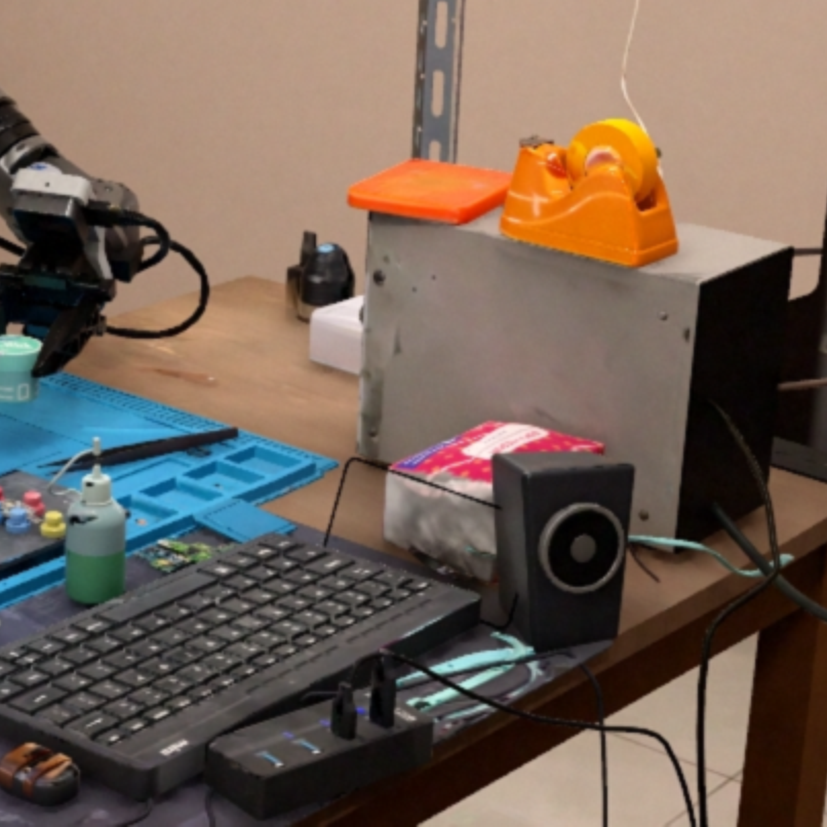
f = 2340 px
Of the orange tape dispenser and the usb hub at (335, 741), the more remote from the camera is the orange tape dispenser.
The orange tape dispenser has a width of 0.3 feet.
To fit around the black speaker at (544, 532), the fingers should spread 0.2 feet.
At its longest, the black speaker at (544, 532) measures roughly 0.3 feet.
